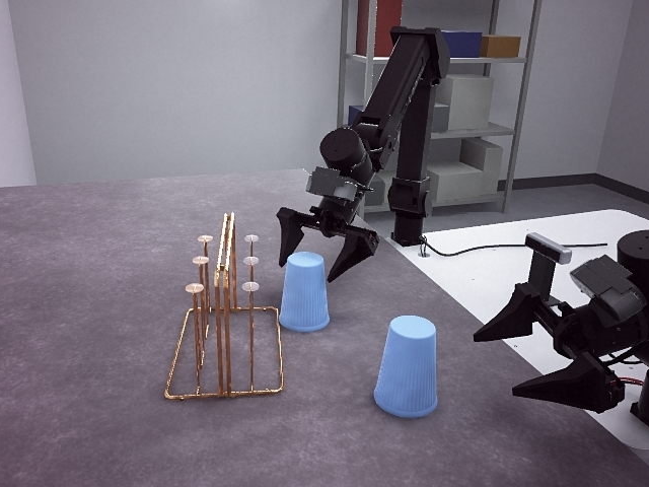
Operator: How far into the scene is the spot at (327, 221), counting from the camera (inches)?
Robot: Around 35.5 inches
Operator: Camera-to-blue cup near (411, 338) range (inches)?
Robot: Around 26.8 inches
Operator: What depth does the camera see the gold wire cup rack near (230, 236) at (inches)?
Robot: Around 30.4 inches
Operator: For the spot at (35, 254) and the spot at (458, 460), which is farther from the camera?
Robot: The spot at (35, 254)
